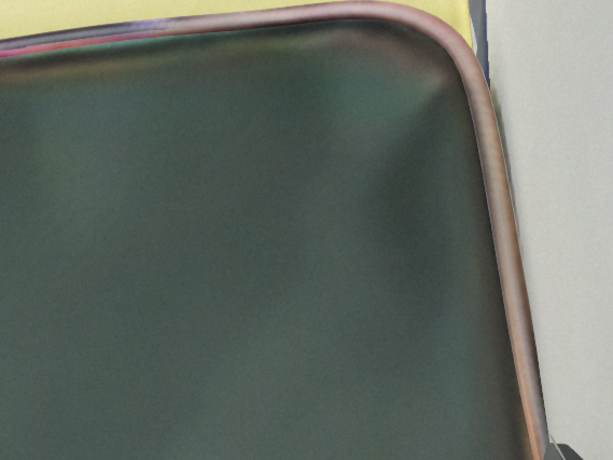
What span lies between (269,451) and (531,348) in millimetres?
46

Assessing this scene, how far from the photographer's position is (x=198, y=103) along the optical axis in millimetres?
189

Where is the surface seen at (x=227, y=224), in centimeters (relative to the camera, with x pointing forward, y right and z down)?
(17.7, -1.5, -0.1)

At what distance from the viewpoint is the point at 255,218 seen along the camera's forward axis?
0.177m

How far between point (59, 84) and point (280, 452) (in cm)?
8.9

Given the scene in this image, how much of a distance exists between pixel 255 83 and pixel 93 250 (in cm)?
4.6

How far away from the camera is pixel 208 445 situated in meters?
0.160

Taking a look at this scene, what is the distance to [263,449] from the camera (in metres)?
0.159

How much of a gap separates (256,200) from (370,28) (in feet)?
0.148

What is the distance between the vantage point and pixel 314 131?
18.4 cm

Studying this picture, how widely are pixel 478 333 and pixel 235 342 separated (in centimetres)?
4.2

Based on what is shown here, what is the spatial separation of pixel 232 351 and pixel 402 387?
0.099ft

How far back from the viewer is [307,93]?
0.617 ft

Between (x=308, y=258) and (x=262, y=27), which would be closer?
(x=308, y=258)

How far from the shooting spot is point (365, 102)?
0.186 metres

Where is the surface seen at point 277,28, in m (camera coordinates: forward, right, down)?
(0.198, -0.006, -0.042)

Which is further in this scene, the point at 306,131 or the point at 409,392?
the point at 306,131

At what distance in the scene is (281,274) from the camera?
172mm

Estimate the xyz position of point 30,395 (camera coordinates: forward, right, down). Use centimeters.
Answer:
(16.6, -4.8, 2.9)

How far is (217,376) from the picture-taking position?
0.540ft
